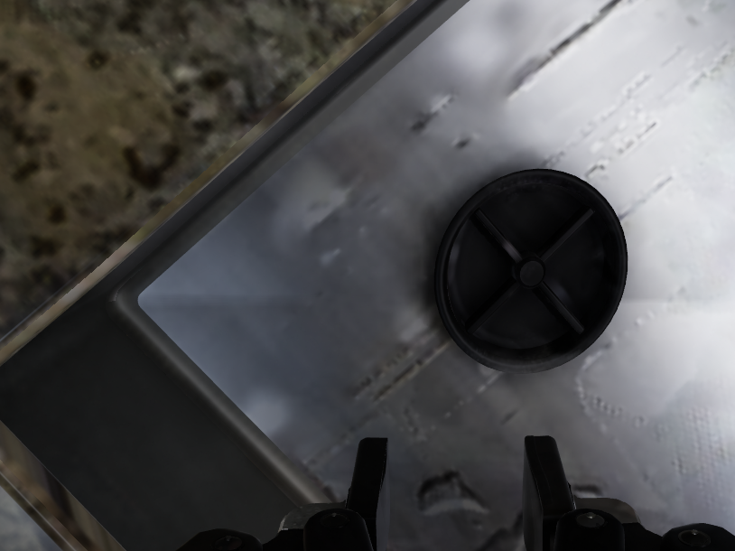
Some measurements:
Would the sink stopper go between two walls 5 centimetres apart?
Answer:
no
